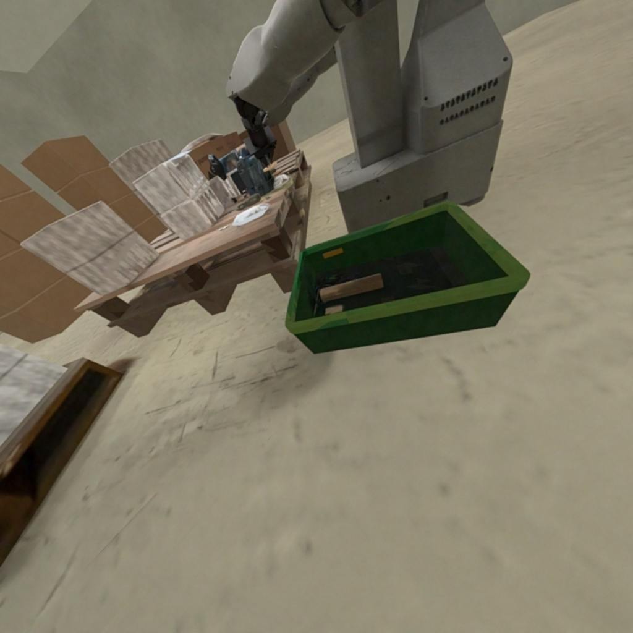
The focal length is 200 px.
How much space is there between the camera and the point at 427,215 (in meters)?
0.57

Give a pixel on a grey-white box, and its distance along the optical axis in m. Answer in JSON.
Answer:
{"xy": [182, 185], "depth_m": 0.796}

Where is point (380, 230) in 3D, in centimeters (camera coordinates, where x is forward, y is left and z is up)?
(61.3, -19.9, 26.6)

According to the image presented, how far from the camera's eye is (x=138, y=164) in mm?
932

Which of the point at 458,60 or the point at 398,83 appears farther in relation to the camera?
the point at 398,83

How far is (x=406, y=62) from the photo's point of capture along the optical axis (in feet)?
2.12

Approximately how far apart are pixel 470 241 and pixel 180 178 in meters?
1.04

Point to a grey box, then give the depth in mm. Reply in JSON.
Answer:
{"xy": [70, 249], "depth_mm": 669}

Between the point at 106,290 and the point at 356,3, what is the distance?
112.6 cm

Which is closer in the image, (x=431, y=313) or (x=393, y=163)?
(x=431, y=313)

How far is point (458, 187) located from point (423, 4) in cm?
48.0

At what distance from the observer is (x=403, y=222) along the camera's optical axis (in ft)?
1.94

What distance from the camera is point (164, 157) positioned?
102.2 cm

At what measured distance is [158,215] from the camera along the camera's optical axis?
3.650ft

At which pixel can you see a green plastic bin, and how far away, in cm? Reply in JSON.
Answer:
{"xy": [494, 277], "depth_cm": 40.9}

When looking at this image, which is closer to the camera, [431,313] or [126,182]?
[431,313]

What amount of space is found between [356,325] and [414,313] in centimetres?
12.4

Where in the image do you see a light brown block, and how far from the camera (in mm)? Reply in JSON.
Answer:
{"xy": [366, 282], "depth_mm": 554}

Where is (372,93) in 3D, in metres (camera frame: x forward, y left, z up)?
(0.612, -0.173, 0.693)

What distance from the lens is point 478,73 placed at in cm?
50.5

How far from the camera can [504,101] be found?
528 millimetres
